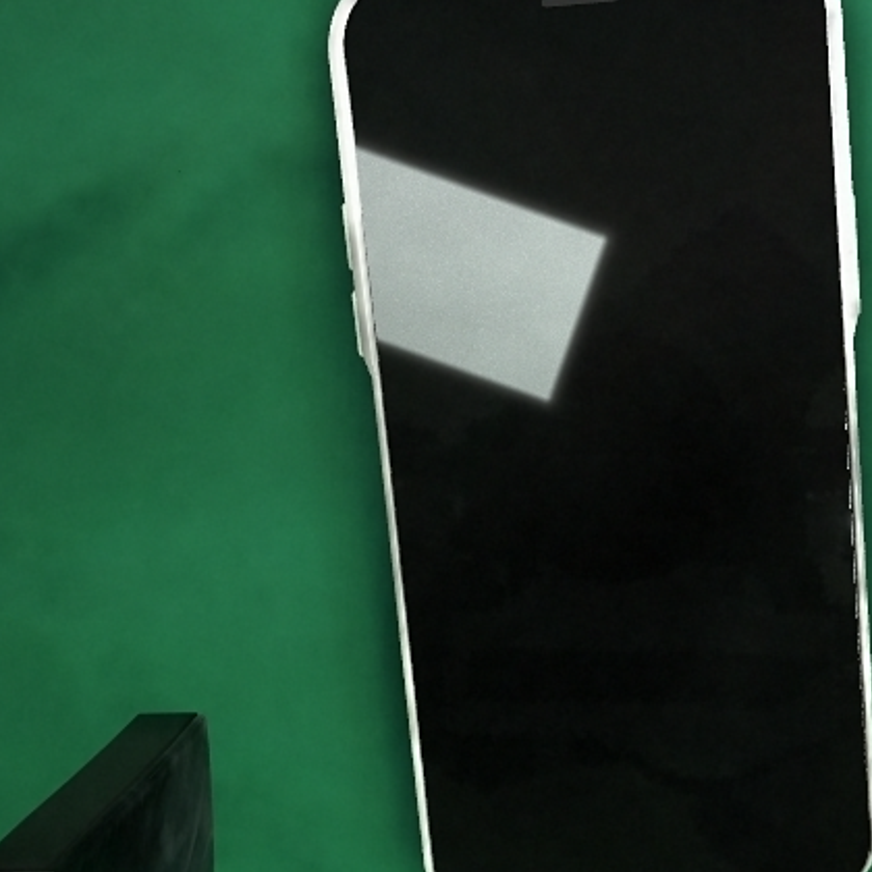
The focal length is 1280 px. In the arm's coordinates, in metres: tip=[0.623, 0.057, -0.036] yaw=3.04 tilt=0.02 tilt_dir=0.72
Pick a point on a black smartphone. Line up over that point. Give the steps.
Black smartphone: at (650, 563)
Spot straight below the gripper: (585, 633)
Error right in the picture ~ 0.010 m
Error up in the picture ~ 0.011 m
Picture right, in the arm's axes = (cos(yaw), sin(yaw)) = (cos(3.04), sin(3.04)) = (-0.995, 0.101)
Picture up, in the arm's axes = (-sin(yaw), cos(yaw)) = (-0.101, -0.995)
Move = error right * picture right + error up * picture up = 0.010 * (-0.995, 0.101) + 0.011 * (-0.101, -0.995) = (-0.011, -0.010) m
Target = tip + move = (0.623, 0.057) + (-0.011, -0.010) = (0.612, 0.047) m
Distance to move = sqrt((-0.011)**2 + (-0.010)**2) = 0.015 m
Already lined up (within 0.02 m)? 0.015 < 0.02, so yes
